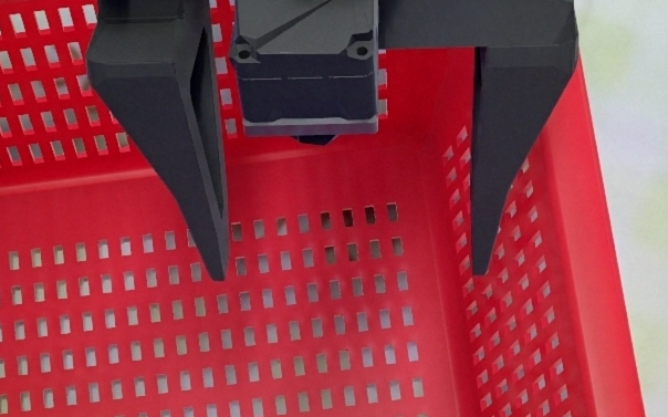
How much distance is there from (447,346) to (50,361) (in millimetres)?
127

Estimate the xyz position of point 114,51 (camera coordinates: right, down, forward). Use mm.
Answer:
(-49, -35, 433)

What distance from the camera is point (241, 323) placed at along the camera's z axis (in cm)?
63.0

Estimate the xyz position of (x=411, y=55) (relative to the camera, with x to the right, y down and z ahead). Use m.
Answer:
(0.024, -0.048, 0.614)

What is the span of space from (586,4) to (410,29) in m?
0.259

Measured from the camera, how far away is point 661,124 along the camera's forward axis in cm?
65.5

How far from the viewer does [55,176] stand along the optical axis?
2.119 ft

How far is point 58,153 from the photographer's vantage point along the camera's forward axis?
65.7 centimetres

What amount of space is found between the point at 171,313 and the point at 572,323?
0.157 m

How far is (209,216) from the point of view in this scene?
46.5cm

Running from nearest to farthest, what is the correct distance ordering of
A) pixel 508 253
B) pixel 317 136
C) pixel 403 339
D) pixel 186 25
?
pixel 317 136 → pixel 186 25 → pixel 508 253 → pixel 403 339

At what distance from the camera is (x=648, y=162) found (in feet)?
2.137

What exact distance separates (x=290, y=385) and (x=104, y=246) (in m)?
0.079

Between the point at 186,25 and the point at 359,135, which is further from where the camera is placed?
the point at 359,135

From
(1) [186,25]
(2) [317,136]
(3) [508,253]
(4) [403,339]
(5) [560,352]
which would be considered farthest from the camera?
(4) [403,339]

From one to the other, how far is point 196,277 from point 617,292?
0.549 ft

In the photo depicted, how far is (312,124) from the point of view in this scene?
1.185 ft

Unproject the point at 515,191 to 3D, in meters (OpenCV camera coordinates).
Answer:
(0.053, -0.005, 0.567)

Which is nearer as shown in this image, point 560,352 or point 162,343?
point 560,352

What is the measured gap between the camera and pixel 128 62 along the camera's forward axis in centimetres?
42.7

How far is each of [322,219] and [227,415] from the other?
0.074 meters

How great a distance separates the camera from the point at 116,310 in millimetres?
632
